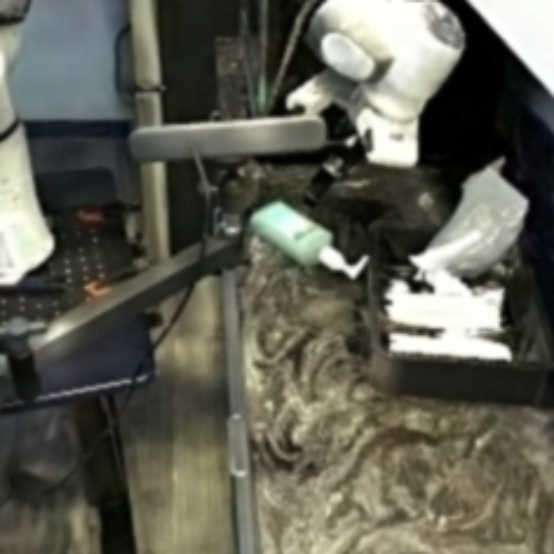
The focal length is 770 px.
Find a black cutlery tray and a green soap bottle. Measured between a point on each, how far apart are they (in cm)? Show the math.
Black cutlery tray: pixel (442, 379), depth ~ 99.6 cm
Green soap bottle: pixel (308, 240), depth ~ 122.7 cm
Difference in the image plane ~ 24.1 cm
Depth difference = 122.7 - 99.6 = 23.1 cm
Distance = sqrt(difference in the image plane**2 + depth difference**2) = sqrt(24.1**2 + 23.1**2) = 33.4 cm
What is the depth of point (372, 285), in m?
1.080
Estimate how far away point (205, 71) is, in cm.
206.5
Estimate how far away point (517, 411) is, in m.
1.008
